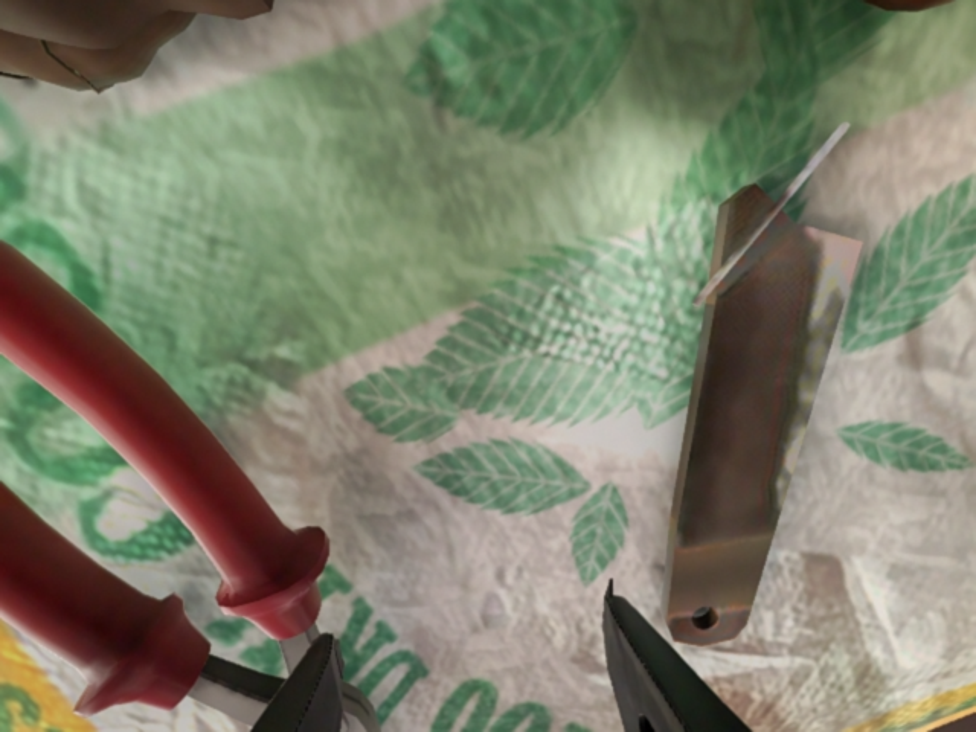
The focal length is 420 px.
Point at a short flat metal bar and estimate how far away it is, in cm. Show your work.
Location: (751, 327)
Edge pixels: (672, 640), (798, 224)
Span in the image = sqrt((798 - 672)^2 + (640 - 224)^2) = 435 px
Actual span: about 13.0 cm
Distance = focal length * actual span / span in the image = 420 * 13.0 / 435 = 12.6 cm
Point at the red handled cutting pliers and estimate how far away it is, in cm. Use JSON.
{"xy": [252, 574], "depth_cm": 10.6}
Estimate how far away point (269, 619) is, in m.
0.110
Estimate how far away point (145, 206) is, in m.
0.108
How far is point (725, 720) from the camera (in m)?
0.060
